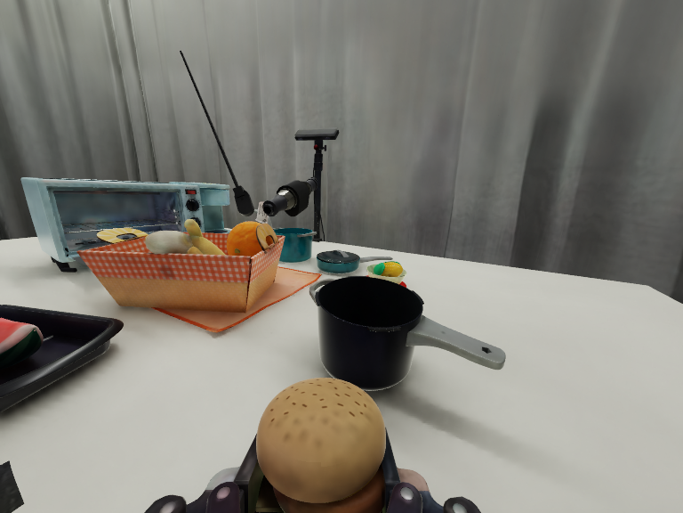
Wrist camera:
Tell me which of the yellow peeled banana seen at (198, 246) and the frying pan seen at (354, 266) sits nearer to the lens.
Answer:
yellow peeled banana
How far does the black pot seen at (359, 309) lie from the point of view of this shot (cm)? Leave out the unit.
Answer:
33.1
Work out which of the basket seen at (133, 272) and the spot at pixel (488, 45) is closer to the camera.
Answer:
basket seen at (133, 272)
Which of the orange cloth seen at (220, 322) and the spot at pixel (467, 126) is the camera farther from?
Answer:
spot at pixel (467, 126)
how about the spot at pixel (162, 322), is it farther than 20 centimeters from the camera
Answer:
yep
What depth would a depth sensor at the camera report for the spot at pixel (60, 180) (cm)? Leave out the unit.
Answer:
50.7
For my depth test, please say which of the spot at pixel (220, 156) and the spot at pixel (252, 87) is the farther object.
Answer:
spot at pixel (220, 156)
